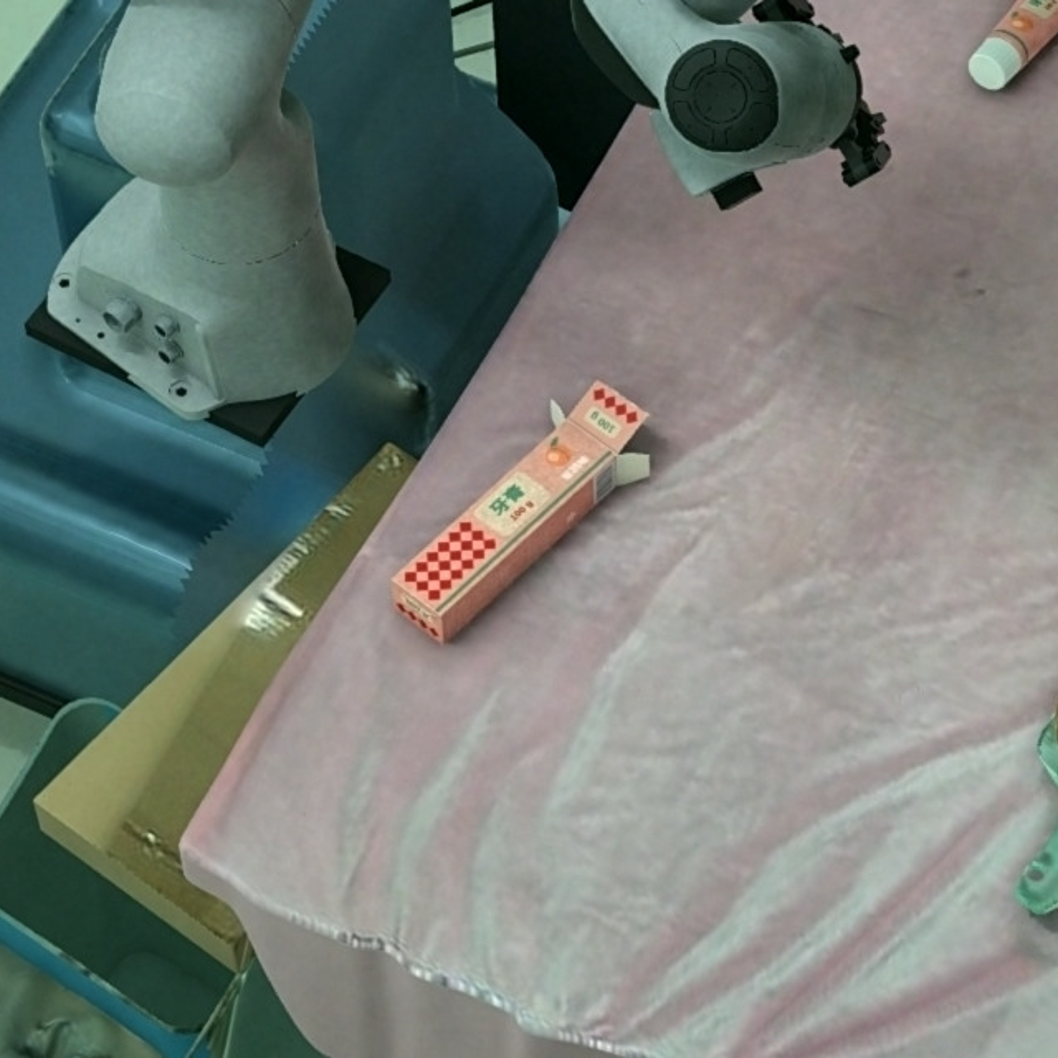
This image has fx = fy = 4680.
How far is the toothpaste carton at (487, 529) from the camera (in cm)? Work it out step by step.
Real size ≈ 22.1 cm
Edge pixels: (394, 606), (637, 406)
Apparent size = √((637 - 394)² + (606 - 406)²) = 315 px
Depth = focal length · real size / apparent size = 4680 · 22.1 / 315 = 328.3 cm
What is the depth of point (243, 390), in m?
3.289
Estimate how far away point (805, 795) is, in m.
3.098
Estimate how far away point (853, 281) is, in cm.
334.2
